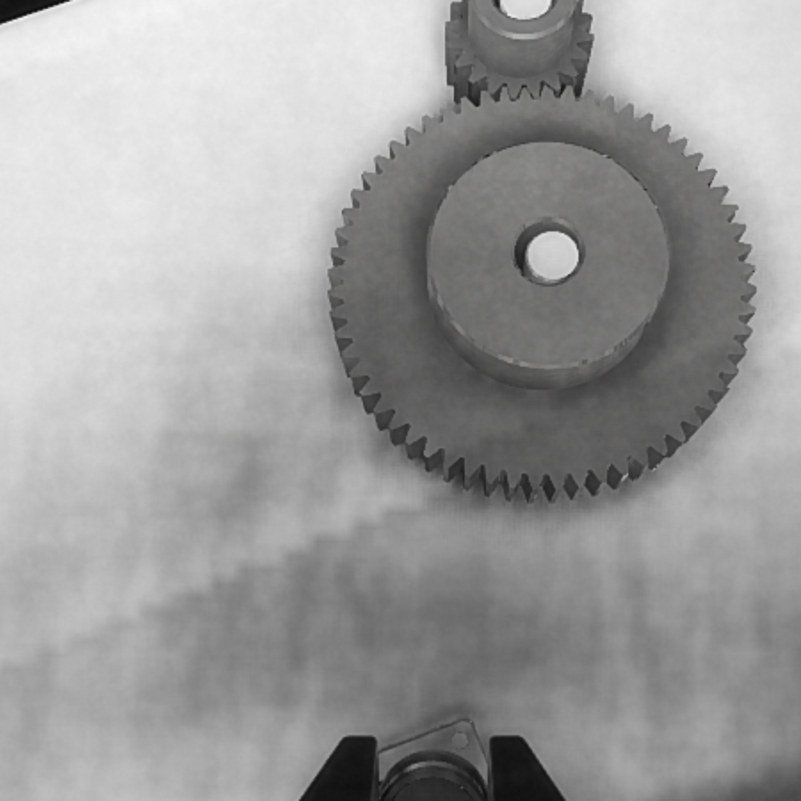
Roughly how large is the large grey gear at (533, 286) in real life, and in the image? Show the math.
Actual span ≈ 6.1 cm
Endpoints: (385, 156), (697, 429)
Apparent span = √((697 - 385)² + (429 - 156)²) = 415 px
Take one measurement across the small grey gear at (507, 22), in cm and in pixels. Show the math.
Actual span ≈ 2.2 cm
Endpoints: (445, 28), (590, 15)
Apparent span = √((590 - 445)² + (28 - 15)²) = 146 px
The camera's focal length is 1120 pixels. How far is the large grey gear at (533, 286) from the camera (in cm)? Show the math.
Distance = focal length × actual span / apparent span = 1120 × 6.1 / 415 = 16.5 cm
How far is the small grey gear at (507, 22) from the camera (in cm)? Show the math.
Distance = focal length × actual span / apparent span = 1120 × 2.2 / 146 = 16.9 cm
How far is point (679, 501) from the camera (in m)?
0.168
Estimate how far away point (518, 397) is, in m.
0.161
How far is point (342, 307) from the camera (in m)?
0.164
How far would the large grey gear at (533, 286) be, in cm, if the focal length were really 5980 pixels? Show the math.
Distance = focal length × actual span / apparent span = 5980 × 6.1 / 415 = 87.9 cm
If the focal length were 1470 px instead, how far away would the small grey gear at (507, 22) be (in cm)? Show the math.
Distance = focal length × actual span / apparent span = 1470 × 2.2 / 146 = 22.2 cm
